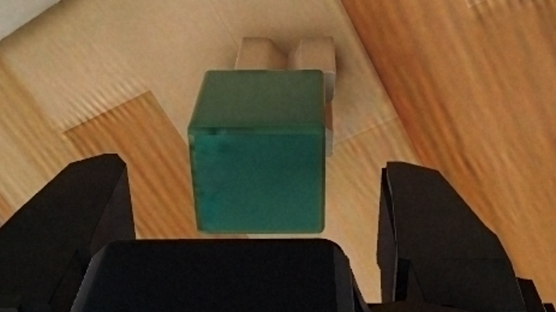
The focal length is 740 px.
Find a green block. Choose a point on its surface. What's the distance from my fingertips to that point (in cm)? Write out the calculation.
Where the fingertips would meet: pixel (257, 204), depth ≈ 15.7 cm
Green block: pixel (259, 169), depth ≈ 16.0 cm
Forward = object depth − fingertip depth = 16.0 − 15.7 = 0.3 cm
Right of the fingertips ≈ 0.0 cm
Down from the fingertips ≈ -0.7 cm
Total distance = √(forward² + right² + down²) = √(0.3² + 0.0² + (-0.7)²) = 0.8 cm
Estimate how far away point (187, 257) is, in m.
0.081
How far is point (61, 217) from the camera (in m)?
0.127
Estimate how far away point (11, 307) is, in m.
0.107
